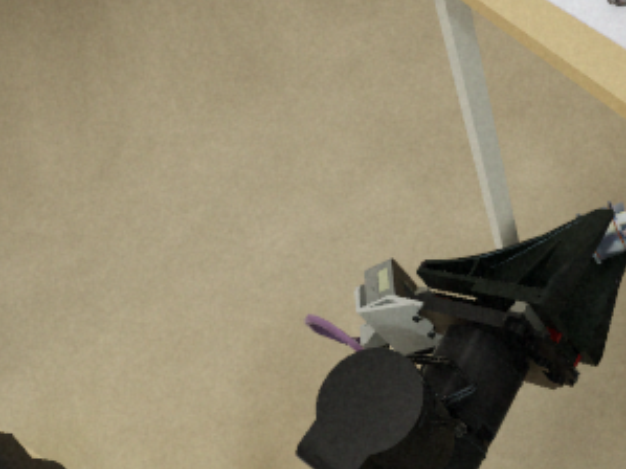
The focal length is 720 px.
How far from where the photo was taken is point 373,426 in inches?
13.29

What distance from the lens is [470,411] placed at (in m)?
0.401

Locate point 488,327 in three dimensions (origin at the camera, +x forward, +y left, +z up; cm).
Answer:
(41.0, -10.3, -5.4)

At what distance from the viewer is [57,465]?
0.864ft

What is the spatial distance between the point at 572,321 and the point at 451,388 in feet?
0.311

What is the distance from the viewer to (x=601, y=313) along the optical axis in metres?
0.429

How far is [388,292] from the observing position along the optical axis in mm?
486

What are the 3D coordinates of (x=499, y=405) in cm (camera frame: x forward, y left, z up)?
(40.9, -11.0, -10.0)

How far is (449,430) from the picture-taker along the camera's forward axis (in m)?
0.369

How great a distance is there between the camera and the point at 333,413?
0.351 metres

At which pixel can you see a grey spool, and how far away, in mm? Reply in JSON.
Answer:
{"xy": [618, 235], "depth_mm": 430}

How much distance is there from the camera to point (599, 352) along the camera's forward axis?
431 mm
